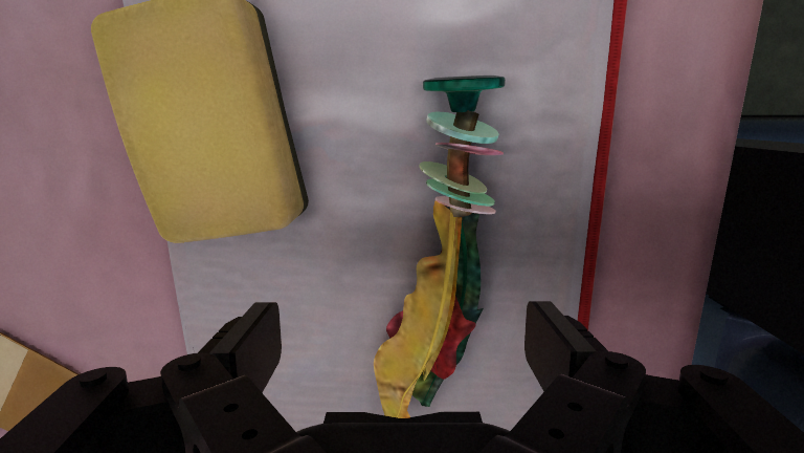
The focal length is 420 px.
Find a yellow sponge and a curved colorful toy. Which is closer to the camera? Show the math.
Yellow sponge: at (217, 142), depth ≈ 19.3 cm
Curved colorful toy: at (436, 309), depth ≈ 21.6 cm
Compare the depths: 19.3 < 21.6
Closer to the camera: yellow sponge
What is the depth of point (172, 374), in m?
0.094
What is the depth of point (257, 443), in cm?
6.6
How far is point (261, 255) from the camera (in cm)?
24.2
